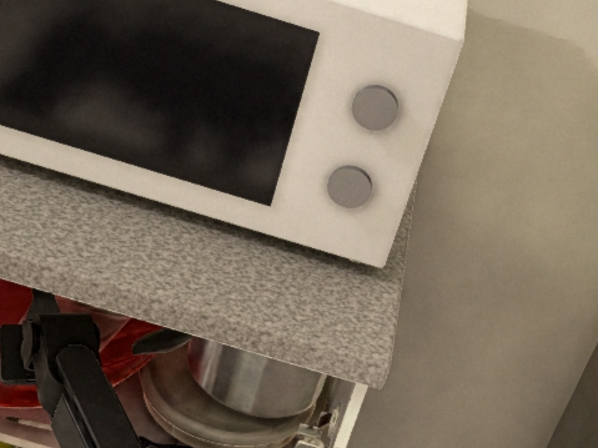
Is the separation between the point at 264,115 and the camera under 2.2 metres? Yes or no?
yes
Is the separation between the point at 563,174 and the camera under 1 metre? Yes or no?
no
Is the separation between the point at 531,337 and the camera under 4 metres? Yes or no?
yes
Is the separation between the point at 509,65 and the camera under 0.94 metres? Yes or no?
no
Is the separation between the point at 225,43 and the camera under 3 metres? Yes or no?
yes
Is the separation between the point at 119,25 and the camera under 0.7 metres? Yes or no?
no
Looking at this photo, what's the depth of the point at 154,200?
1.28 metres
